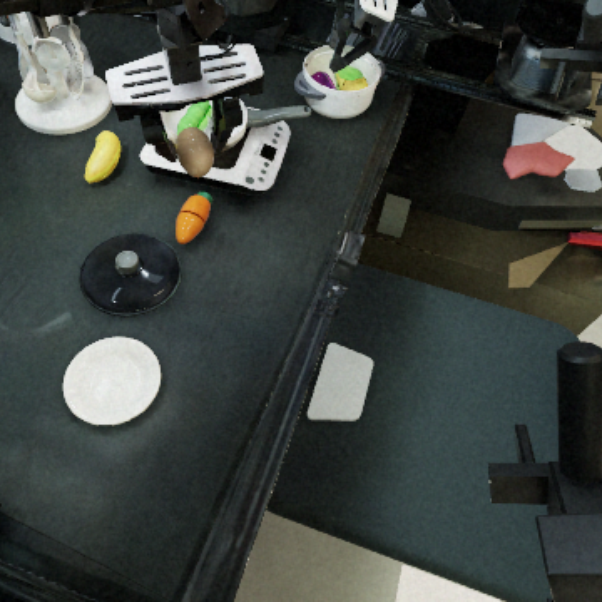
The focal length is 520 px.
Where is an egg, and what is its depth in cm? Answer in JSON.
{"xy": [193, 142], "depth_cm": 59.0}
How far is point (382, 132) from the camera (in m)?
0.800
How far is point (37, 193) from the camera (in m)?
0.700
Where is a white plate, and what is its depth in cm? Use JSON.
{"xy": [122, 395], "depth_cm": 55.0}
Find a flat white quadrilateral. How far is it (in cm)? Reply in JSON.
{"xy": [352, 387], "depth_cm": 80.3}
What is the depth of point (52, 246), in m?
0.654
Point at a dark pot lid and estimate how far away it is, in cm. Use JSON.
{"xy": [131, 288], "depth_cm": 60.8}
